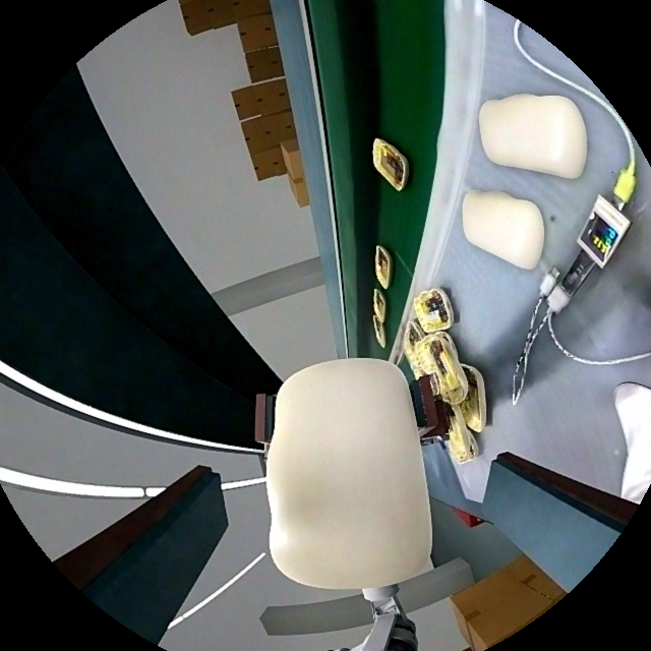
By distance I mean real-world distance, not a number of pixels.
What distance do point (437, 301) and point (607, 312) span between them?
22.9cm

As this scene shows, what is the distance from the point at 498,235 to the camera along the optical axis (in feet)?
0.538

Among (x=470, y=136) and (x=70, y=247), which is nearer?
(x=470, y=136)

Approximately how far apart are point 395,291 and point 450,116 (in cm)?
39.9

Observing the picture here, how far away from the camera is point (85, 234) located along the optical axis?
501 mm

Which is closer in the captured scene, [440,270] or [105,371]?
[440,270]

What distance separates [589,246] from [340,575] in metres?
0.206

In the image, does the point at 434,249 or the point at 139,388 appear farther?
the point at 139,388

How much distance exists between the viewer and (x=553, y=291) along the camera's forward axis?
13.1 cm

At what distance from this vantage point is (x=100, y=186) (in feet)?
1.448

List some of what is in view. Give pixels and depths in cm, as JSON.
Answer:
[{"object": "cream rounded tray", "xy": [376, 493], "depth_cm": 6.2}]

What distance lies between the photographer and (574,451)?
0.412ft

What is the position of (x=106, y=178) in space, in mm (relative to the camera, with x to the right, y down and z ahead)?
(-649, -435, 439)

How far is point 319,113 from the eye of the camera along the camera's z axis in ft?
1.627

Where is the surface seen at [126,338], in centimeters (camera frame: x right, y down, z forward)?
(-77.7, 5.0, 75.7)

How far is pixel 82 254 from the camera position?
0.533 metres

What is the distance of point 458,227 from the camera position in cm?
23.8

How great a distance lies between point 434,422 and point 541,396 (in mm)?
195
